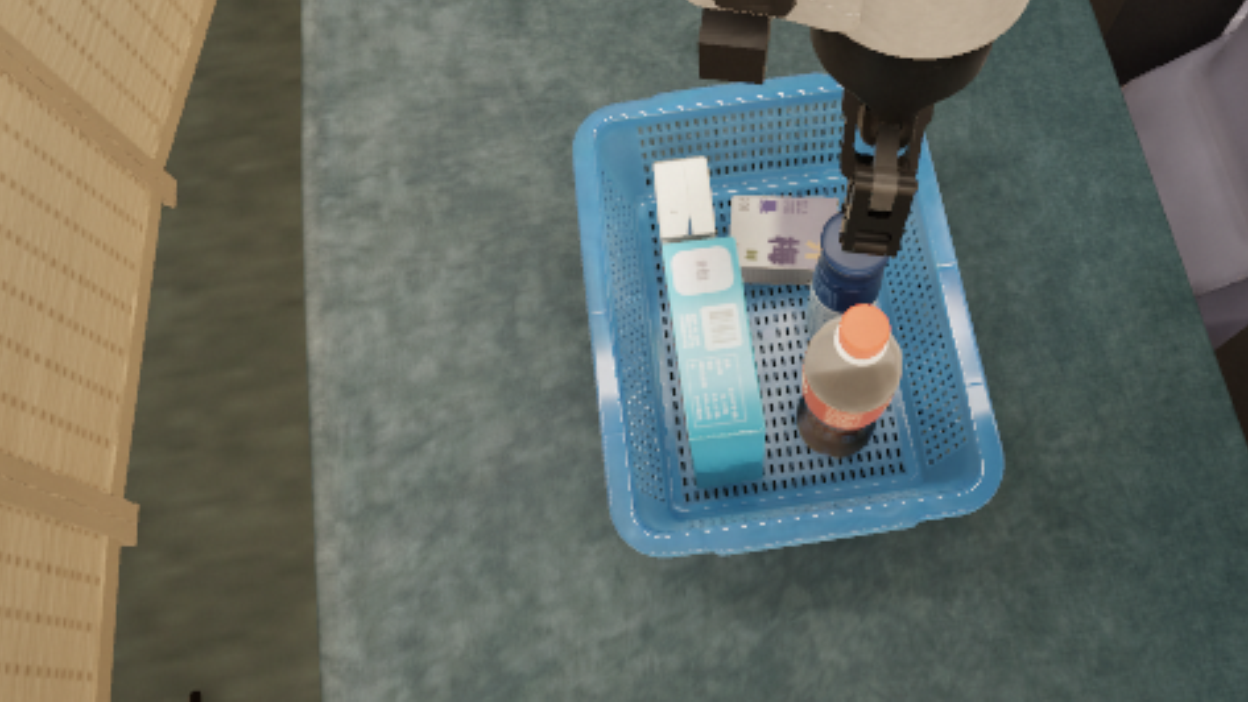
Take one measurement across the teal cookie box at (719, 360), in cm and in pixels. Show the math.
Real size ≈ 5.0 cm
Edges: (678, 366), (754, 355)
Apparent size = √((754 − 678)² + (366 − 355)²) = 77 px
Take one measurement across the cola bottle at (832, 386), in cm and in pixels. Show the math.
Real size ≈ 5.7 cm
Edges: (802, 377), (888, 404)
Apparent size = √((888 − 802)² + (404 − 377)²) = 90 px
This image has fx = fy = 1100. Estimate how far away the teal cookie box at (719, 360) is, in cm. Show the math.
Depth = focal length × real size ÷ apparent size = 1100 × 5.0 ÷ 77 = 71.4 cm
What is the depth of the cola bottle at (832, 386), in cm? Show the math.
Depth = focal length × real size ÷ apparent size = 1100 × 5.7 ÷ 90 = 69.7 cm
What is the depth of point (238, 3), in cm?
193.1
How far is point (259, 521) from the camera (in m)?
1.563
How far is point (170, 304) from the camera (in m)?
1.704
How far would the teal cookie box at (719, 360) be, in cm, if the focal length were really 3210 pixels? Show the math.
Depth = focal length × real size ÷ apparent size = 3210 × 5.0 ÷ 77 = 208.4 cm
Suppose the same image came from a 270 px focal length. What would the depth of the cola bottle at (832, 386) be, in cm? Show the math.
Depth = focal length × real size ÷ apparent size = 270 × 5.7 ÷ 90 = 17.1 cm
